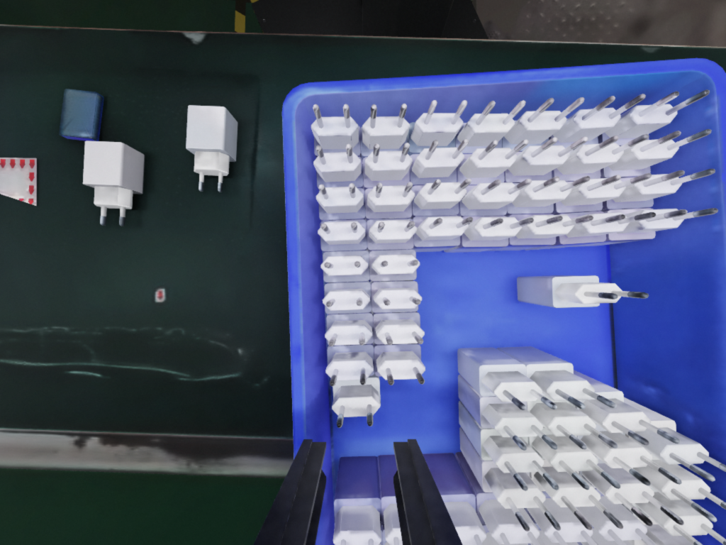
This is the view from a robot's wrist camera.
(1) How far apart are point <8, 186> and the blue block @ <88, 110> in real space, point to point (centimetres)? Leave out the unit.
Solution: 12.1
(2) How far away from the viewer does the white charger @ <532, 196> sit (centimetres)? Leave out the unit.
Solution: 16.3
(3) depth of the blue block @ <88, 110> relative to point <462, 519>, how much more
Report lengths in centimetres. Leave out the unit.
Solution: 7.2
